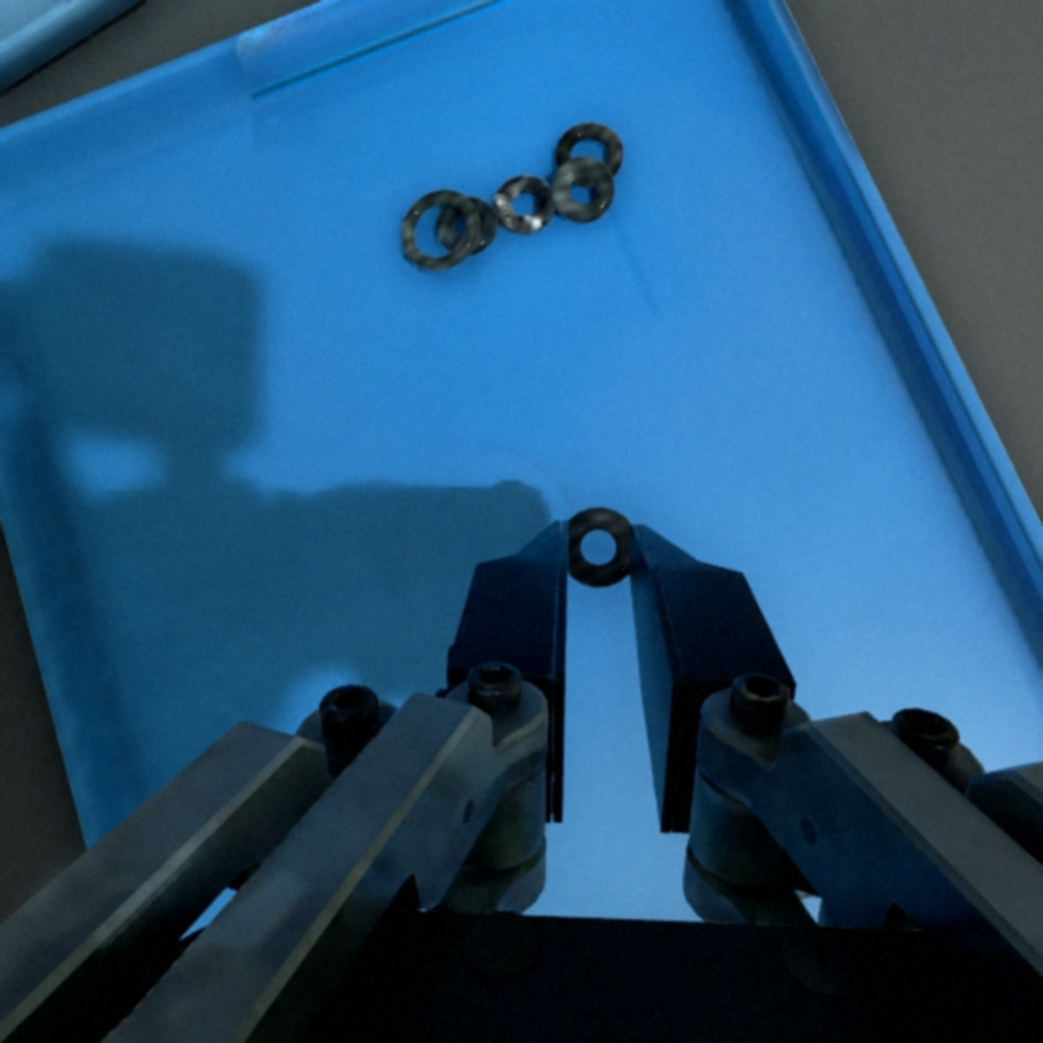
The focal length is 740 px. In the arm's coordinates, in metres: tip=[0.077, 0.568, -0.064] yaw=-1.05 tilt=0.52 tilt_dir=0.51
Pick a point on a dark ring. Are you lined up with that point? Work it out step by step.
Dark ring: pixel (589, 127)
Going straight down, the gripper lands at: (591, 549)
Error right in the picture ~ -0.002 m
Error up in the picture ~ 0.100 m
Picture right, in the arm's axes = (cos(yaw), sin(yaw)) = (cos(-1.05), sin(-1.05)) = (0.498, -0.867)
Picture up, in the arm's axes = (-sin(yaw), cos(yaw)) = (0.867, 0.498)
Move = error right * picture right + error up * picture up = -0.002 * (0.498, -0.867) + 0.100 * (0.867, 0.498) = (0.086, 0.052) m
Target = tip + move = (0.077, 0.568) + (0.086, 0.052) = (0.163, 0.620) m
Length of the move = sqrt(0.086**2 + 0.052**2) = 0.100 m
Lined up (within 0.02 m)? 0.100 >= 0.02, so no
